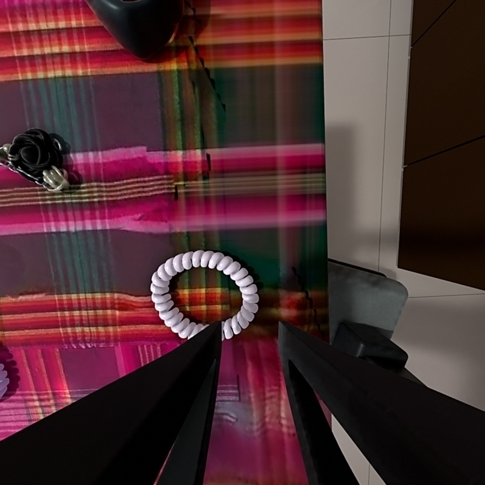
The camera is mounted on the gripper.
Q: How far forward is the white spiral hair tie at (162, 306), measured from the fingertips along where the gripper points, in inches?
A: 0.4 inches.
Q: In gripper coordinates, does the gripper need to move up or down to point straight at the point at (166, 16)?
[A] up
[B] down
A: A
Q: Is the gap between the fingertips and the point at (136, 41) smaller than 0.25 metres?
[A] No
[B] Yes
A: B
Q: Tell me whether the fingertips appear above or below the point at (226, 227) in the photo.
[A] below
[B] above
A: A
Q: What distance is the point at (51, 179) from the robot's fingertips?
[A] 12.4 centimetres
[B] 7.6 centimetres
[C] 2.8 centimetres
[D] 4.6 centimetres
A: A
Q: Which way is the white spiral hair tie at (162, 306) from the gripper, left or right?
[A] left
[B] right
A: A
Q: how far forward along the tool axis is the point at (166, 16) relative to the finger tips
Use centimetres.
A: 0.7 centimetres.
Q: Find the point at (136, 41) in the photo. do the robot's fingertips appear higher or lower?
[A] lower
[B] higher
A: A
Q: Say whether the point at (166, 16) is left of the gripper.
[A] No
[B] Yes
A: B
